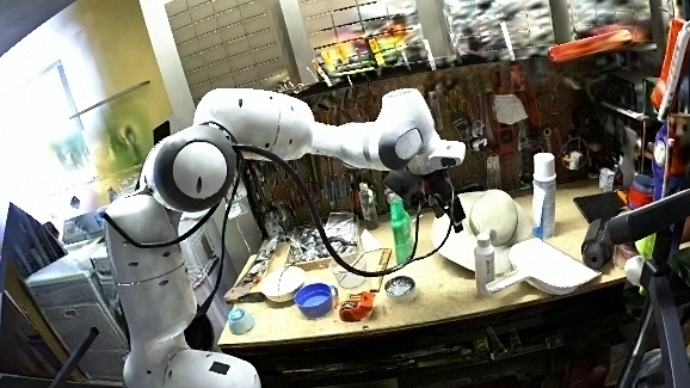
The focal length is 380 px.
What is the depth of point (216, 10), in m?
0.96
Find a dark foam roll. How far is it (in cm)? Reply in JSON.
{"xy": [598, 253], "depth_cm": 83.2}
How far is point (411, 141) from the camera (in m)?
0.69
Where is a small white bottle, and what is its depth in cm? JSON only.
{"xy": [482, 258], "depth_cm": 86.9}
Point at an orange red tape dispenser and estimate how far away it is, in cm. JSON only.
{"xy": [355, 307], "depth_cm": 97.2}
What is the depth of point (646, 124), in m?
0.90
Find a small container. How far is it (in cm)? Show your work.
Location: (399, 288)
Opposite edges: (385, 292), (415, 287)
Span in the image = sqrt((415 - 385)^2 + (292 - 287)^2) = 30 px
Actual span ≈ 8.3 cm
Distance from the camera = focal length * actual span / span in the image = 380 * 8.3 / 30 = 105.1 cm
